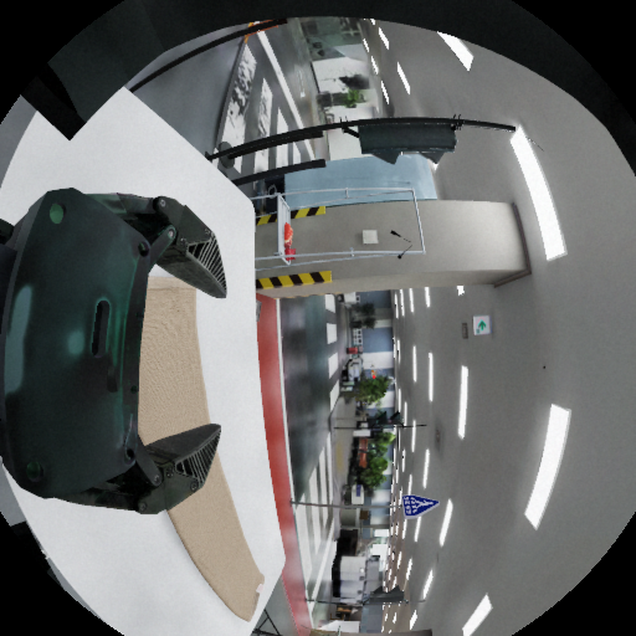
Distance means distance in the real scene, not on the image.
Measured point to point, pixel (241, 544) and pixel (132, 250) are 63.1cm apart.
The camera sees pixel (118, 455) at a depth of 5.4cm.
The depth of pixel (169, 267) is 13.1cm.
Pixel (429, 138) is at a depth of 136.2cm.
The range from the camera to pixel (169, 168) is 32.0cm.
